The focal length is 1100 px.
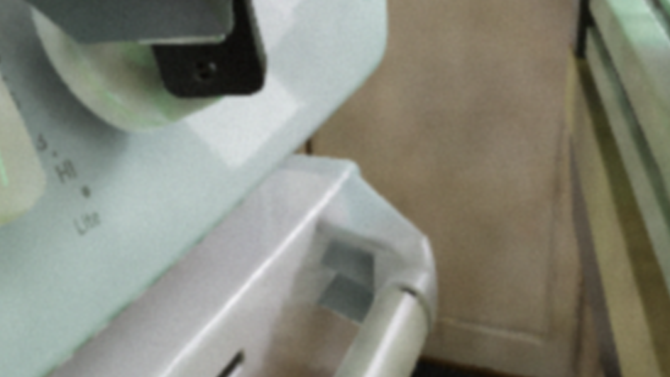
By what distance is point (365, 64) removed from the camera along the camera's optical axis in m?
0.374

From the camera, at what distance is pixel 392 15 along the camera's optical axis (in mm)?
1661

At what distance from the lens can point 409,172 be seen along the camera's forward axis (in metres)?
1.741

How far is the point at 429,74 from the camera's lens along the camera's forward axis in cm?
167.1

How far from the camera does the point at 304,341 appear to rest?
1.257 feet

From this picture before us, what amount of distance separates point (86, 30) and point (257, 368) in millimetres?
182

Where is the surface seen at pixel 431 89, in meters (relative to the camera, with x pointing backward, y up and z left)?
(-1.678, 0.146, -0.141)

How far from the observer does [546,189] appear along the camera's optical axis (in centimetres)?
166.3

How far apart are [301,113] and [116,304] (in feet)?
0.364

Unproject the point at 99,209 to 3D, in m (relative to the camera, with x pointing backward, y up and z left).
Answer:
(-0.241, -0.004, 0.052)

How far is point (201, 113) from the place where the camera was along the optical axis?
0.936 feet

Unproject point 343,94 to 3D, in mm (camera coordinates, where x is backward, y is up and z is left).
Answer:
(-356, 30, -2)

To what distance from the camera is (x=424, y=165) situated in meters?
1.727

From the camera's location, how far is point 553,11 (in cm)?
156.7
